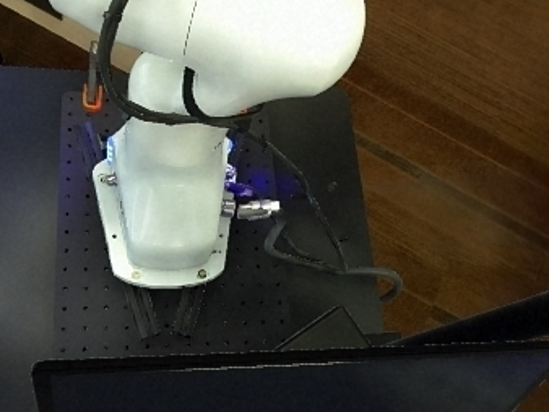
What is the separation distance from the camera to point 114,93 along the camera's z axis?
411 millimetres

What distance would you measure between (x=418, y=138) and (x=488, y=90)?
0.393 m

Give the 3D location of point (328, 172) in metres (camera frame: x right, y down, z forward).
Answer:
(0.080, -0.050, 0.872)

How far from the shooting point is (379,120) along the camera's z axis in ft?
6.537

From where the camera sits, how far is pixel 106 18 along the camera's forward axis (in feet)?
1.197

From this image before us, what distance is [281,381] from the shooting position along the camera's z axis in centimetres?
37.4

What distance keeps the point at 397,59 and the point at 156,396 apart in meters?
1.954

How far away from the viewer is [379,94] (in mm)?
2037

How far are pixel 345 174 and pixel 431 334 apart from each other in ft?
1.027

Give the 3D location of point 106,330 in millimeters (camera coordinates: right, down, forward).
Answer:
(-211, 155, 684)

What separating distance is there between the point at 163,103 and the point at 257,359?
26.5 centimetres

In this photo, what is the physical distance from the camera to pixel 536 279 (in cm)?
190.8

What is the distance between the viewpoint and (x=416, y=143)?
1.996m

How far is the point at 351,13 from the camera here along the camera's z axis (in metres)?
0.414

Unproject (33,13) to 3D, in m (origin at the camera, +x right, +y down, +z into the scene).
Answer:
(-0.498, -0.395, 1.124)

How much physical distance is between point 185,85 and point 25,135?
380 mm

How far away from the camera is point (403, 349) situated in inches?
15.01
